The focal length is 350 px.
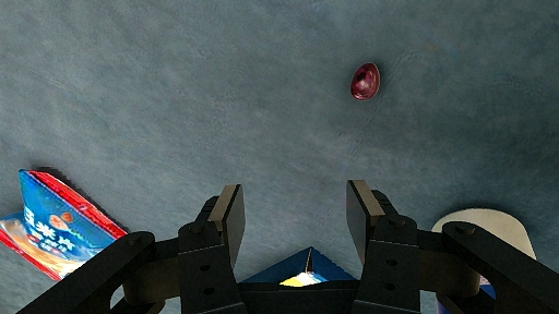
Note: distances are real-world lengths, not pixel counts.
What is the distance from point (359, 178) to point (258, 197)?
0.093 m

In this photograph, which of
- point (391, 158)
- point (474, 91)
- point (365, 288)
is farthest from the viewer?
point (391, 158)

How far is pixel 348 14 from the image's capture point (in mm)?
197

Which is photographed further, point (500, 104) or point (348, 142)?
point (348, 142)

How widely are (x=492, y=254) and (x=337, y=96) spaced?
0.155 metres

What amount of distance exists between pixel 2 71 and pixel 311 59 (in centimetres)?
26.1

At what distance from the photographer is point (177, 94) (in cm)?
26.2

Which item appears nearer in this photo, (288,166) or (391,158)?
(391,158)

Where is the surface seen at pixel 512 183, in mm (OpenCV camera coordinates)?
(159, 18, 239)

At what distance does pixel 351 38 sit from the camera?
0.205 metres

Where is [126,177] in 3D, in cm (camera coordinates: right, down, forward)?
(-14.9, 2.0, 34.1)

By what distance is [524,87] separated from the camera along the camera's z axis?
0.199 metres

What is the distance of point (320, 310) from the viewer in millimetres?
76

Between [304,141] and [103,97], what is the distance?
16.6 cm

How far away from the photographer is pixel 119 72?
10.34 inches

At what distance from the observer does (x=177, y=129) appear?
0.933 feet

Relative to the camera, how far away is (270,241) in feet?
1.143

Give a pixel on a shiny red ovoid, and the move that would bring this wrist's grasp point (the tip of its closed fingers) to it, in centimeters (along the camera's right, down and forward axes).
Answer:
(361, 81), offset (4.1, -6.5, 5.0)
